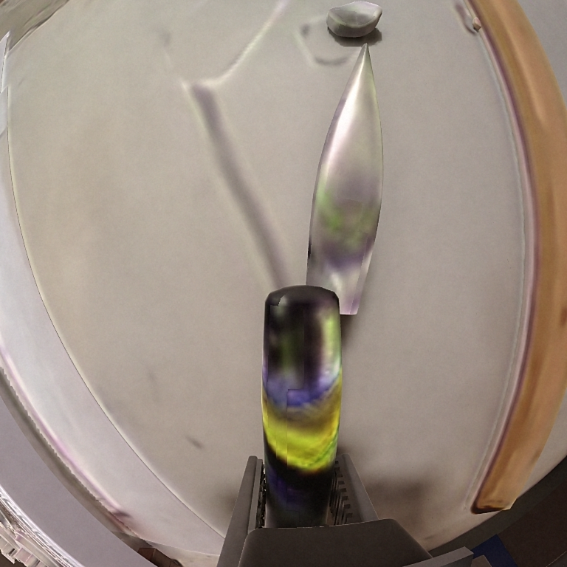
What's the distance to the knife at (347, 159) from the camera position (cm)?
6.5 centimetres

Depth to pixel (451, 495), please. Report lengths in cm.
14.6 centimetres

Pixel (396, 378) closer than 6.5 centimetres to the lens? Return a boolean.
false

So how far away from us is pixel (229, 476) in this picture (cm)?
13.9 centimetres

